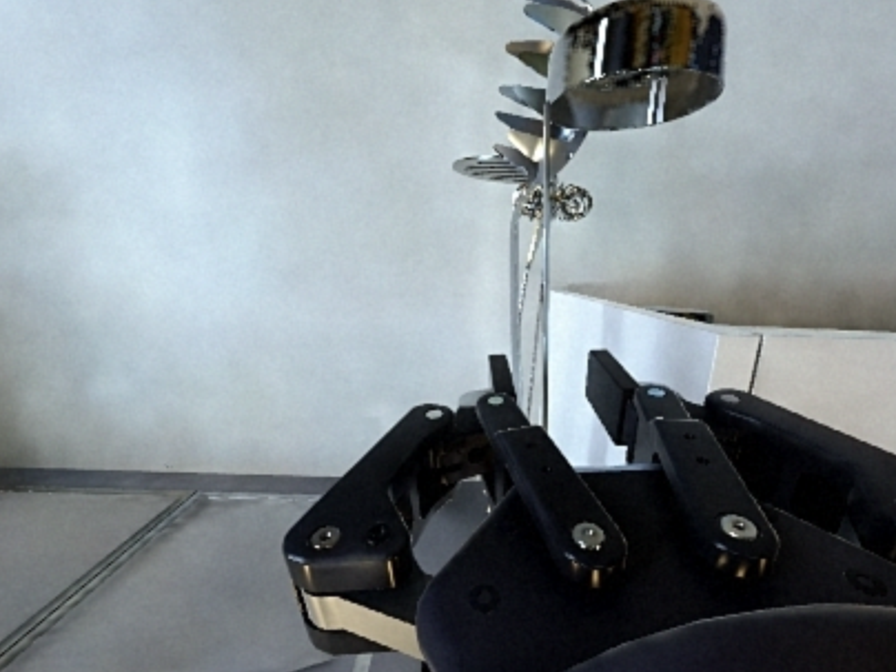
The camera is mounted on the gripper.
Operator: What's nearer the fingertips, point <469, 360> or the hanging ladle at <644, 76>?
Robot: hanging ladle
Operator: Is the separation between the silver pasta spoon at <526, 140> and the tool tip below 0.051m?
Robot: no
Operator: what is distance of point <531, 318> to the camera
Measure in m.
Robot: 0.503
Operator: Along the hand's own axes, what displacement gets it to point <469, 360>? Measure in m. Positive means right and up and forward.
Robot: (-0.025, -0.130, 0.323)
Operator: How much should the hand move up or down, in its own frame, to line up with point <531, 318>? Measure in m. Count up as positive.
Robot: -0.077
